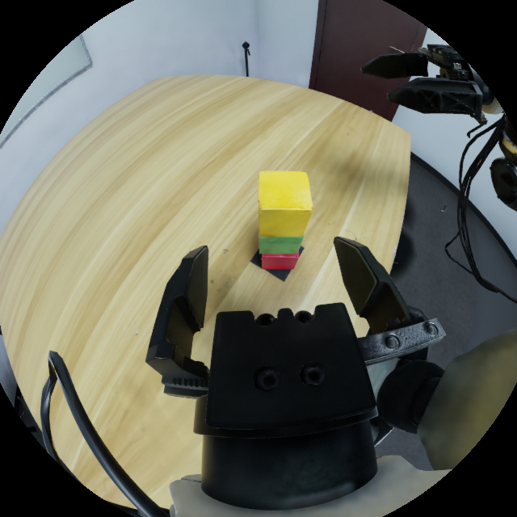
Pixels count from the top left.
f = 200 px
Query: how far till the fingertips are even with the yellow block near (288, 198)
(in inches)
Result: 1.0 inches.
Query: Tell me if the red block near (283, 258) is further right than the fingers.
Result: Yep.
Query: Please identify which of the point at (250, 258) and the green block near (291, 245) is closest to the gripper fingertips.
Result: The green block near (291, 245).
